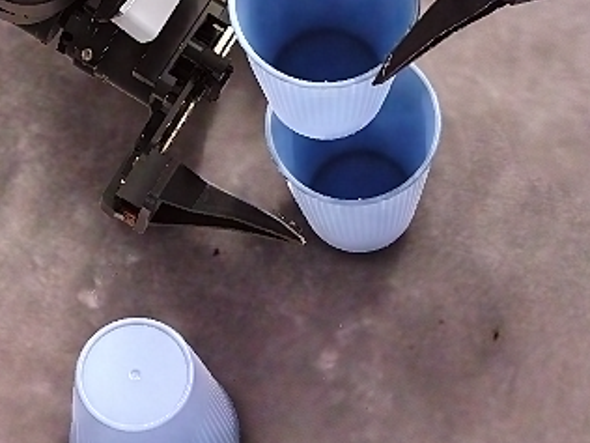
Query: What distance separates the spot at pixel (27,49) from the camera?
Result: It's about 178 cm away.
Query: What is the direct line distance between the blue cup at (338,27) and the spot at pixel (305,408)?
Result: They're about 21 cm apart.
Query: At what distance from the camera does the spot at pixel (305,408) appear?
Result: 170 cm or so.
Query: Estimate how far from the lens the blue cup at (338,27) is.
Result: I'd say 161 cm.
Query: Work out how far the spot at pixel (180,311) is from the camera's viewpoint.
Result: Roughly 172 cm.
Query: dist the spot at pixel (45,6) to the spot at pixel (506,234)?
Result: Estimated: 26 cm.
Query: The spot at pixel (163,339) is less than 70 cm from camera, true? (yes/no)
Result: no
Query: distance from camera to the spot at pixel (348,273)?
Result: It's about 173 cm away.
